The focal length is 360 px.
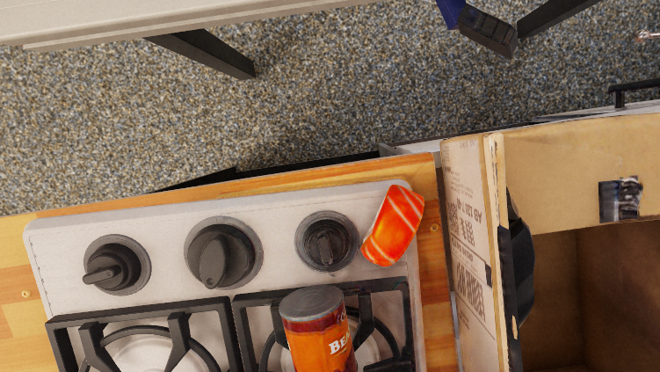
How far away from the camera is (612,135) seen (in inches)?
6.78

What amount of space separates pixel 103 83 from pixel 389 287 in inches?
32.75

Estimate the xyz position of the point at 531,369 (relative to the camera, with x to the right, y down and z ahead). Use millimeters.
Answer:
(177, 161, 290)

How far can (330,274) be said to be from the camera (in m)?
0.287

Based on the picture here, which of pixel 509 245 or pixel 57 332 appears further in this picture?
pixel 57 332

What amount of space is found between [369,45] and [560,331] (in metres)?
0.671

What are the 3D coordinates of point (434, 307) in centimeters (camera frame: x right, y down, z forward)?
(9.2, 10.5, 29.8)

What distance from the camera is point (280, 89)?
0.818 m

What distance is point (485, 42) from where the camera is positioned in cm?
29.8

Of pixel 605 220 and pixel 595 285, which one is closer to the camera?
pixel 605 220

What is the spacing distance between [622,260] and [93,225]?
0.386m

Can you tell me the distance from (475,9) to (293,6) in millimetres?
142

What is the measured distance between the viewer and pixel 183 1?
25.1 centimetres

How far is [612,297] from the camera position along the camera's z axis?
0.784ft

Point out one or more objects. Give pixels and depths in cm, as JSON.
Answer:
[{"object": "stove knob", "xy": [228, 262], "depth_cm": 27.4}, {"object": "orange can", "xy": [315, 358], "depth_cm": 23.4}]

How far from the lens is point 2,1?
26.0 cm

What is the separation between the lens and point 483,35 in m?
0.286

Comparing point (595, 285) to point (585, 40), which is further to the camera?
point (585, 40)
